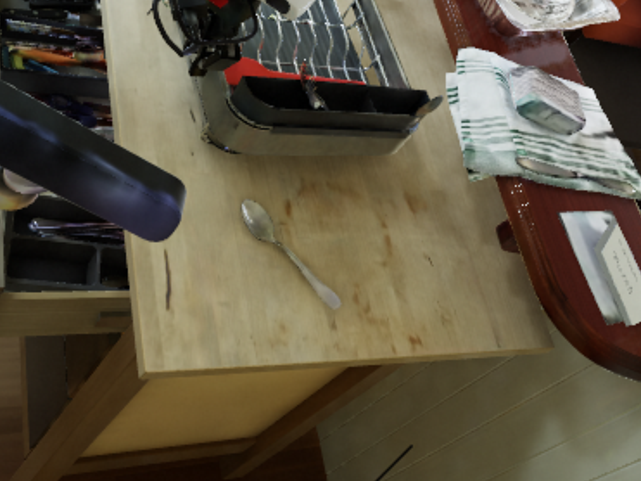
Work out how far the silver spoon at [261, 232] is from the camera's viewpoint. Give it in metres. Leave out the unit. 1.15
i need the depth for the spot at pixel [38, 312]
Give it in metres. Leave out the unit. 1.11
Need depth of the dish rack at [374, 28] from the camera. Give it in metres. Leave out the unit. 1.33
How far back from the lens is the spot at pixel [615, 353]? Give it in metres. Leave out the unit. 1.13
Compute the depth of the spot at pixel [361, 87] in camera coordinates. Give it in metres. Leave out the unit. 1.16
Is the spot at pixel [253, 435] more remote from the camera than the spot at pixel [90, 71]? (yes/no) yes
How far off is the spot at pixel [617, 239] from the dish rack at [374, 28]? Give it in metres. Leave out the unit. 0.52
